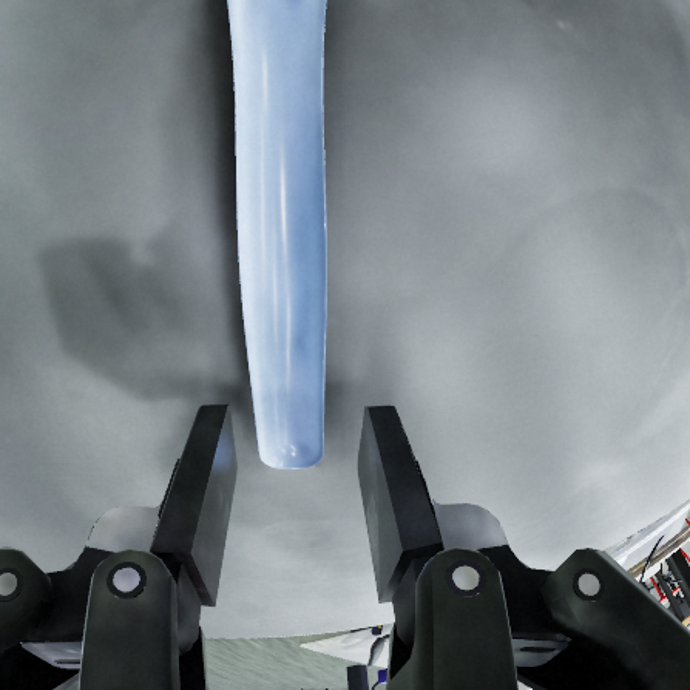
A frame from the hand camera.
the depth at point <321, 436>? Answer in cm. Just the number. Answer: 9.1
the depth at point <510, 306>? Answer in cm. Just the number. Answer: 8.6
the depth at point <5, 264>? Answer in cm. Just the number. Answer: 6.4
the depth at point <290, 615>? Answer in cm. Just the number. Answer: 16.7
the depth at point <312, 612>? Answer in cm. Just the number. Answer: 16.6
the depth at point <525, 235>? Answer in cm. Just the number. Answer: 7.7
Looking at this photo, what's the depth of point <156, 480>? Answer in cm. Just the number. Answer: 10.3
